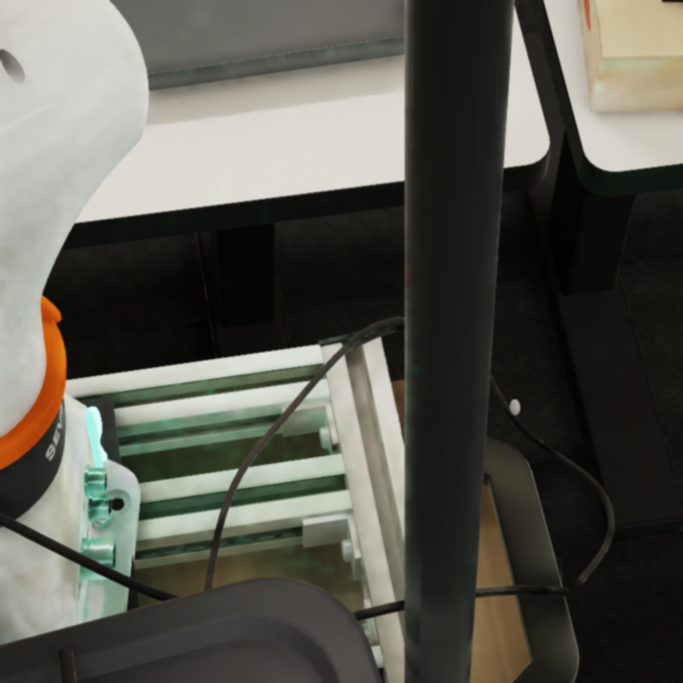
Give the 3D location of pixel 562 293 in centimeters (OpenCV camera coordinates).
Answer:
(22.1, -4.8, 220.0)

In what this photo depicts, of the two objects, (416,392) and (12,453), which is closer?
(416,392)

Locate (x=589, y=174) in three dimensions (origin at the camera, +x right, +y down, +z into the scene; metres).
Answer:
(0.159, -0.107, 1.416)

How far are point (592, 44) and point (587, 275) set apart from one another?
2.540 feet

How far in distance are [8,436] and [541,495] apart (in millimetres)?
1080

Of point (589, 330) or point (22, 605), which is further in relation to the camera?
point (589, 330)

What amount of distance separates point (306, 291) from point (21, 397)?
3.738ft

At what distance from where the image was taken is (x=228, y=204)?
137.6cm

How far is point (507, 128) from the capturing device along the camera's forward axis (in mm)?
1409

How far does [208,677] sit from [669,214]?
1.344 m

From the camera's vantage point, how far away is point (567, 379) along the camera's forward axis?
2180mm

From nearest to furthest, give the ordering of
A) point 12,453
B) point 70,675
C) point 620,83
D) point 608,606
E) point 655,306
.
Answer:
point 70,675
point 12,453
point 620,83
point 608,606
point 655,306

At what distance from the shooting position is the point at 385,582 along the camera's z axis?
1.252m

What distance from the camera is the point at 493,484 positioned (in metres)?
1.297

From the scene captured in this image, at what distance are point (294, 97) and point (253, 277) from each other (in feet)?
2.268

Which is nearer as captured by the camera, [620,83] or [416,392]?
[416,392]

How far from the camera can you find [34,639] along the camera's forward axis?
3.410 feet

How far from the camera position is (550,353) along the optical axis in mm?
2204

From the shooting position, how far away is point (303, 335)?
220.9cm

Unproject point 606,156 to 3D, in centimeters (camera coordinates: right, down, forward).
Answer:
(17.0, -11.8, 141.0)

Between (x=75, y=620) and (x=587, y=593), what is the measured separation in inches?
38.48

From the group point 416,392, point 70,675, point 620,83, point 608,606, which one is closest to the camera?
point 416,392

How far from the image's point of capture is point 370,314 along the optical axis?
7.294 ft
